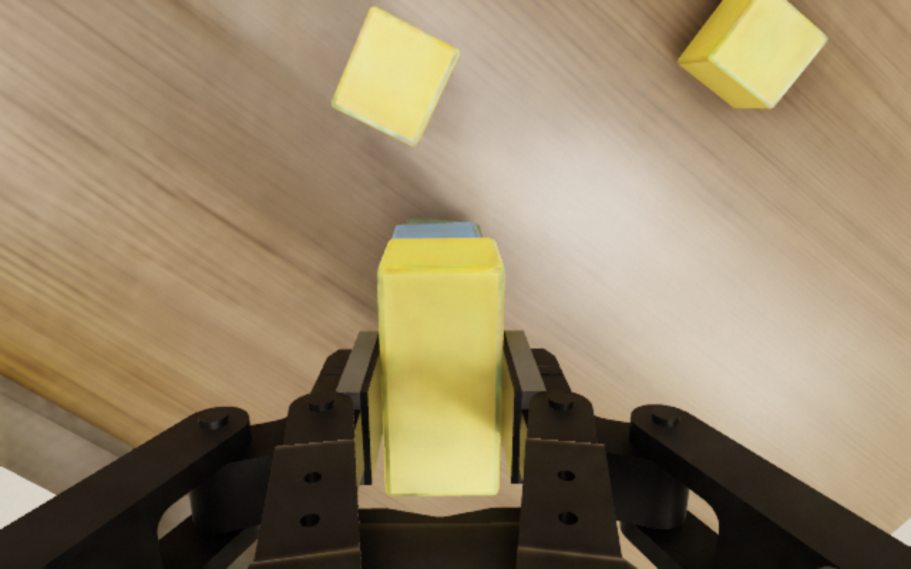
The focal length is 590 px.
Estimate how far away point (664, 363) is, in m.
0.27
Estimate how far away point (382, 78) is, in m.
0.17
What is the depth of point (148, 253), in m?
0.25
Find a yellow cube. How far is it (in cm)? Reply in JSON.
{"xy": [760, 41], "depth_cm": 20.1}
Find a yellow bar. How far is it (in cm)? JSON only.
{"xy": [429, 334], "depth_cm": 13.7}
